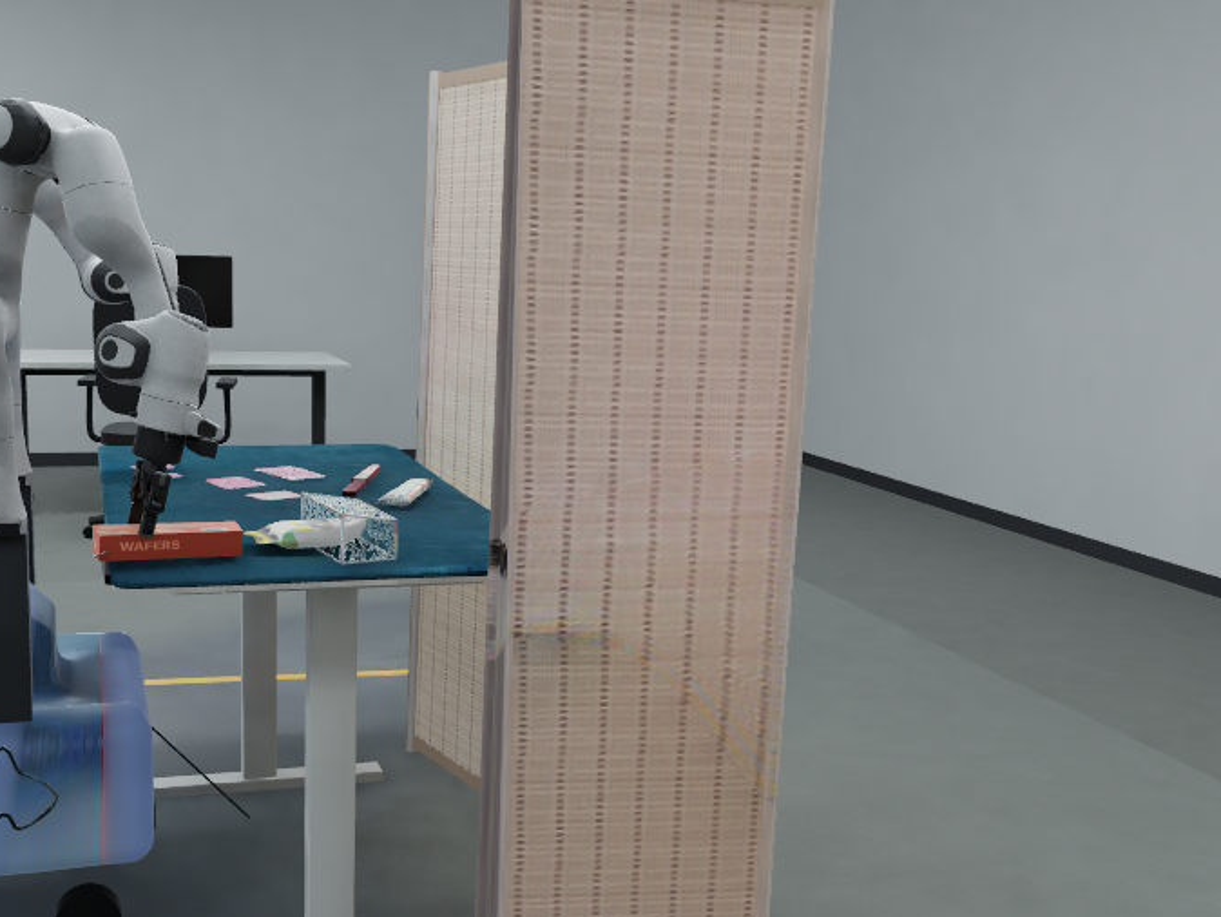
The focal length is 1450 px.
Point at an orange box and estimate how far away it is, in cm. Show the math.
Location: (134, 546)
Edges: (92, 543), (242, 537)
Apparent size = sqrt((242 - 92)**2 + (543 - 537)**2) = 150 px
Actual size ~ 22.5 cm
Depth = focal length * actual size / apparent size = 1450 * 22.5 / 150 = 217.5 cm
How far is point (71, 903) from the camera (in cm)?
266.2
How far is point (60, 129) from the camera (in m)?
2.270
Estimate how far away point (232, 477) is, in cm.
304.3
